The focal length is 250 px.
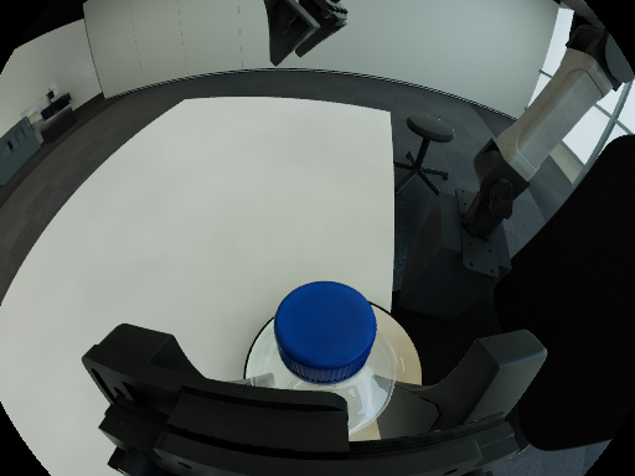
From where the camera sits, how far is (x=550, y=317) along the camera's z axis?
30.6cm

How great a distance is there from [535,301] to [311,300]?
0.538 m

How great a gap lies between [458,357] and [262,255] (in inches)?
18.10

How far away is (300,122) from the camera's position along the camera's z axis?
0.610m

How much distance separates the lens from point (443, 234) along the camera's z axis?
1.156ft

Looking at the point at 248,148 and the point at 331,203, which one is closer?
the point at 331,203

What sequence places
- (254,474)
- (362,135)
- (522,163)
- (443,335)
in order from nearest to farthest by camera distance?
(254,474), (522,163), (443,335), (362,135)

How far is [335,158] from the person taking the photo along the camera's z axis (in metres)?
0.500

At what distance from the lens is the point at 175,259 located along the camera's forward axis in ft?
1.070

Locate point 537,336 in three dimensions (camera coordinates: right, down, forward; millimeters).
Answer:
(443, 198, 326)

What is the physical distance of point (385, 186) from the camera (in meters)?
0.447

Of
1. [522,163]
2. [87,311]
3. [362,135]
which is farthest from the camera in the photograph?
[362,135]

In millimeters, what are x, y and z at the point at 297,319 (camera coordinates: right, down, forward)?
(-6, 24, 69)

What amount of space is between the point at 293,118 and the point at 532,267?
2.284ft

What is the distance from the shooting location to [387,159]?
510mm

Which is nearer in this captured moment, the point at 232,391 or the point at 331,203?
the point at 232,391

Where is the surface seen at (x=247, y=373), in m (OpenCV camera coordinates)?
(-0.069, 0.134, 0.210)

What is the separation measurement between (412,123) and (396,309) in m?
1.241

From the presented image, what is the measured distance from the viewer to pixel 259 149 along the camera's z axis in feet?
1.690

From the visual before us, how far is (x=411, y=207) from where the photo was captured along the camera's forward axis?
1512mm

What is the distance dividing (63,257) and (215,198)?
363 mm

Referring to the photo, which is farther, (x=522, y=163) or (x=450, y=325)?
(x=450, y=325)

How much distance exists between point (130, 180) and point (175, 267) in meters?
0.318
